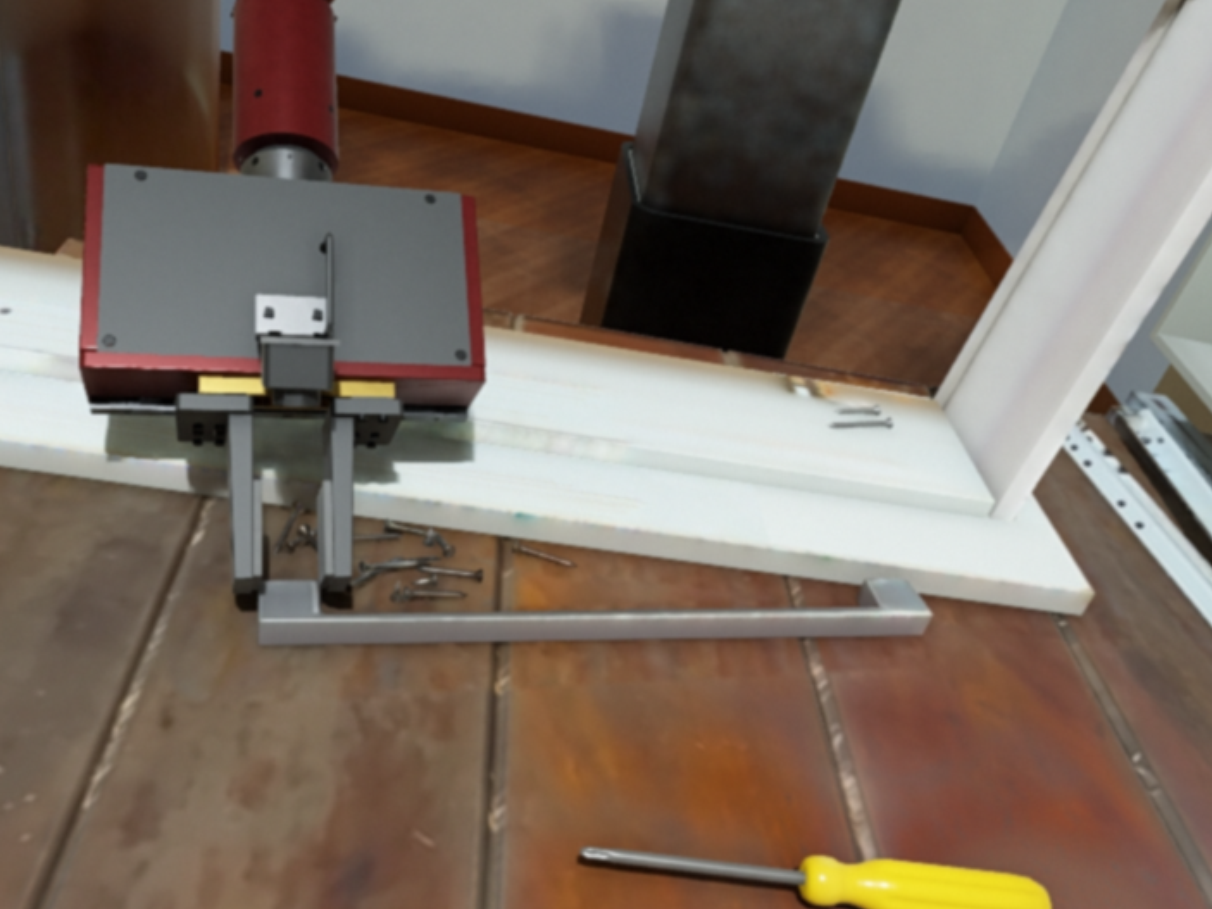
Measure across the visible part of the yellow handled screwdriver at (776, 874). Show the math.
Actual size ≈ 15.5 cm
Edges: (579, 850), (1051, 908)
Size in pixels = √((1051 − 579)² + (908 − 850)²) = 476 px
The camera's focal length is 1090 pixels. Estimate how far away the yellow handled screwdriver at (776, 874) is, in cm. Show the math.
Depth = focal length × actual size ÷ size in pixels = 1090 × 15.5 ÷ 476 = 35.5 cm
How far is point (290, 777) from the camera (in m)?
0.361
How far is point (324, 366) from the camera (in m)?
0.382
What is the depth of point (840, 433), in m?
0.556
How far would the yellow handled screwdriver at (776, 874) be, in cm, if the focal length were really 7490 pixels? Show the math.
Depth = focal length × actual size ÷ size in pixels = 7490 × 15.5 ÷ 476 = 243.9 cm
